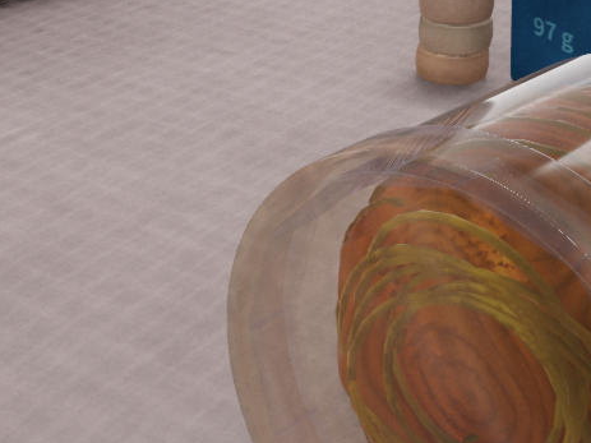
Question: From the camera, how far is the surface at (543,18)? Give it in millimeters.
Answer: 387 mm

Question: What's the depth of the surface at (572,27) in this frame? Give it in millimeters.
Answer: 376 mm

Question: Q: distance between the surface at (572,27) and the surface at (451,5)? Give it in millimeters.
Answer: 41 mm

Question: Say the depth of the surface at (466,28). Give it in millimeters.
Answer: 399 mm

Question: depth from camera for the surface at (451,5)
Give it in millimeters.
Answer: 395 mm

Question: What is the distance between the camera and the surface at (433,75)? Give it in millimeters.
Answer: 409 mm

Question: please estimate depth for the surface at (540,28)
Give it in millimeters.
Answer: 389 mm

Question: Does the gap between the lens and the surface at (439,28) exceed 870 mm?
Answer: No

